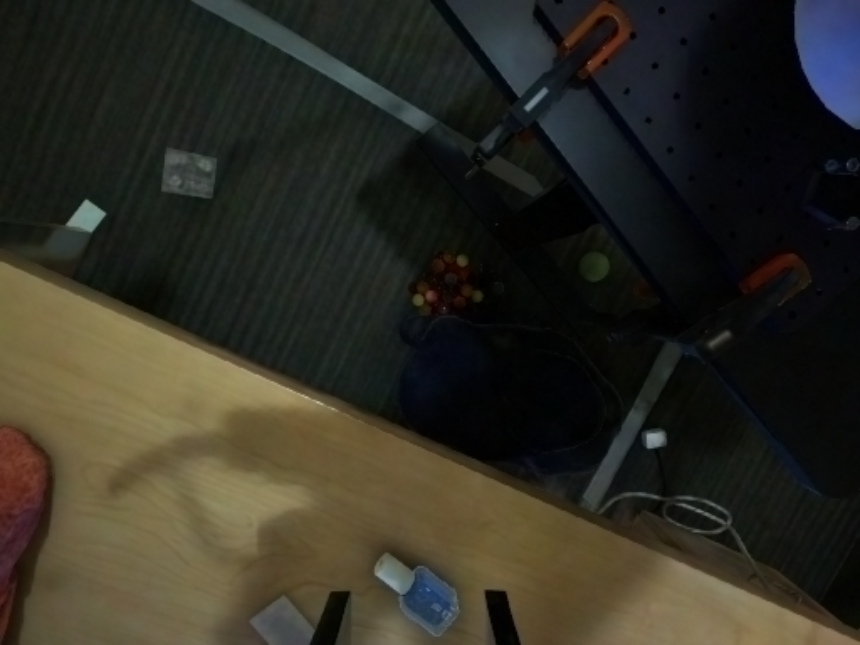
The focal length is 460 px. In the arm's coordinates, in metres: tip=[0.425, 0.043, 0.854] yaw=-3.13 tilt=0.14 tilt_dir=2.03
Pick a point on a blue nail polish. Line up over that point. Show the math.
Blue nail polish: pixel (424, 595)
Where the gripper would land: (404, 324)
Error right in the picture ≈ 0.011 m
Error up in the picture ≈ -0.120 m
Picture right, in the arm's axes = (cos(yaw), sin(yaw)) = (cos(-3.13), sin(-3.13)) = (-1.000, -0.012)
Picture up, in the arm's axes = (-sin(yaw), cos(yaw)) = (0.012, -1.000)
Move = error right × picture right + error up × picture up = 0.011 × (-1.000, -0.012) + (-0.120) × (0.012, -1.000) = (-0.012, 0.120) m
Goal = tip + move = (0.425, 0.043) + (-0.012, 0.120) = (0.413, 0.163) m
Distance to move = √((-0.012)² + 0.120²) = 0.121 m
Already lined up (within 0.02 m)? 0.121 ≥ 0.02, so no
